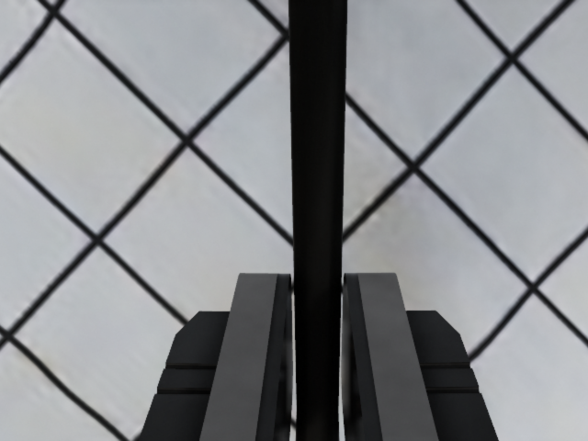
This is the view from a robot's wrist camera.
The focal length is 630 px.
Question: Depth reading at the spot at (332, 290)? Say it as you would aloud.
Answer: eighty-four millimetres

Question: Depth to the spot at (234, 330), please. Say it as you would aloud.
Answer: seventy-one millimetres

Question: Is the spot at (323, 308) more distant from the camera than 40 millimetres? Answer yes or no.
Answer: yes

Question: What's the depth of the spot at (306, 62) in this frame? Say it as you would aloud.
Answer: eighty-two millimetres

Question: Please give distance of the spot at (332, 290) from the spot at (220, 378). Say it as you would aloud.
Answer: twenty-four millimetres

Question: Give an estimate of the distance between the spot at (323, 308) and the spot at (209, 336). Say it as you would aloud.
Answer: sixteen millimetres

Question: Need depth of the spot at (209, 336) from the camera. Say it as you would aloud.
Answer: seventy-seven millimetres

